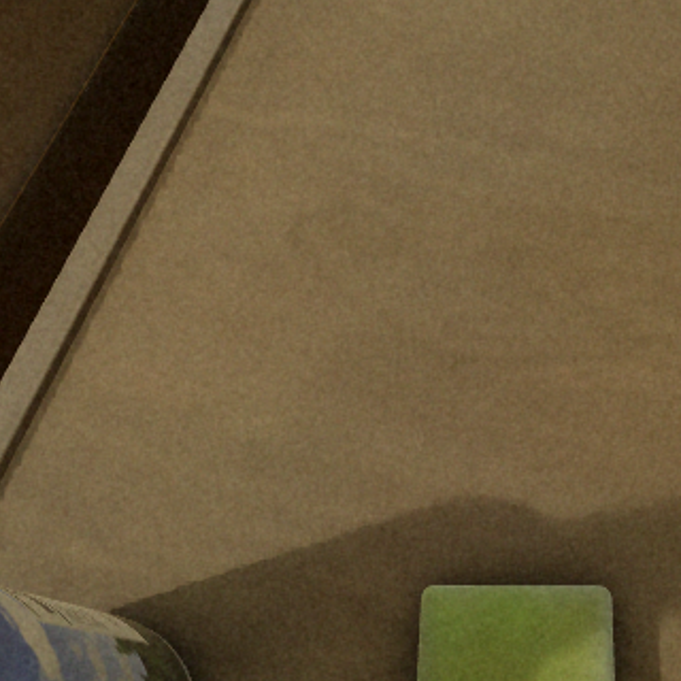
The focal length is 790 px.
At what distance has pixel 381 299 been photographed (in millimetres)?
353

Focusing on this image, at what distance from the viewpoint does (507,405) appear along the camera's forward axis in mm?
319

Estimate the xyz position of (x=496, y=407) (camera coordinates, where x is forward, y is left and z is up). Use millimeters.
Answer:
(320, -66, -28)

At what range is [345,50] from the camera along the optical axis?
1.376 feet

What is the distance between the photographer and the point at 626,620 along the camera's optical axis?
271 millimetres

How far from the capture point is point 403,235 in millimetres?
365

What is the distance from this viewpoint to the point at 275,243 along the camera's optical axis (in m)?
0.376

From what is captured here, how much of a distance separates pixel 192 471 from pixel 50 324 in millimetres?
91

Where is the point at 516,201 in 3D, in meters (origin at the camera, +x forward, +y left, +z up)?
(0.362, -0.083, 0.063)

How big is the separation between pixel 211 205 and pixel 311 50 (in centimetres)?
9.9

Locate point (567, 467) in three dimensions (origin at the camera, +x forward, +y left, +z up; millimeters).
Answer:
(302, -91, -51)

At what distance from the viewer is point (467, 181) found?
1.219ft

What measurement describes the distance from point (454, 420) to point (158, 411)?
12.1cm

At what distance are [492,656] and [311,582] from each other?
7.9 cm

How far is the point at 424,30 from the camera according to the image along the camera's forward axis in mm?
416

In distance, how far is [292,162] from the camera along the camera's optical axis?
0.394 m
